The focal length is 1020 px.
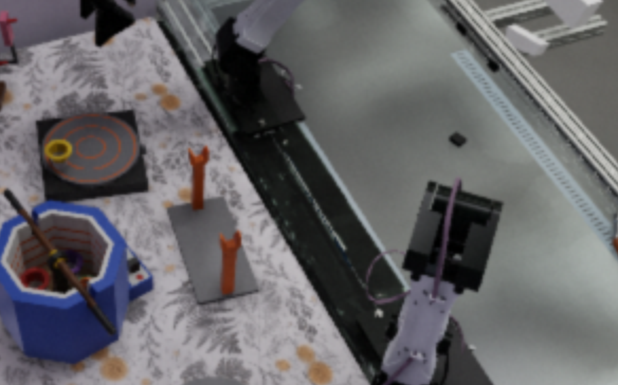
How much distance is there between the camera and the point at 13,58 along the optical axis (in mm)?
1817

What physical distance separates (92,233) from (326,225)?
16.08 inches

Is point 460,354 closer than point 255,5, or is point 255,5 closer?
point 460,354

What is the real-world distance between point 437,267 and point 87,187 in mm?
721

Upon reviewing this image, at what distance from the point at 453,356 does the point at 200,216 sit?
0.468m

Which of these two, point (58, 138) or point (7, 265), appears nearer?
point (7, 265)

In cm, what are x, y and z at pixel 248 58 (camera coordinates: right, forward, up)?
(-10.4, 176.1, 23.2)

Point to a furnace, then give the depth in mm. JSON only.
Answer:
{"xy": [49, 314], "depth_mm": 1388}

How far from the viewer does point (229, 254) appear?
1.512m

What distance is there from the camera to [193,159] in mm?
1594

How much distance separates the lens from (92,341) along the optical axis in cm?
147.4

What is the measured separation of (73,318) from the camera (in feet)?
4.591

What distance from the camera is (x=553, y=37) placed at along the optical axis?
2083 millimetres

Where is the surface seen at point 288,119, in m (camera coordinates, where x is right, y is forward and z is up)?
(-0.037, 1.845, 0.132)

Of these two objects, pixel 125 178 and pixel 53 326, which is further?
pixel 125 178

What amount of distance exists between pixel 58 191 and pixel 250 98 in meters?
0.395

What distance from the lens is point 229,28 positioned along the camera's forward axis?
1756 millimetres

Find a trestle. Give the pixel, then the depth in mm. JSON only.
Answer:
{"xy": [219, 273], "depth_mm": 1612}

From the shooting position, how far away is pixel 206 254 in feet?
5.362
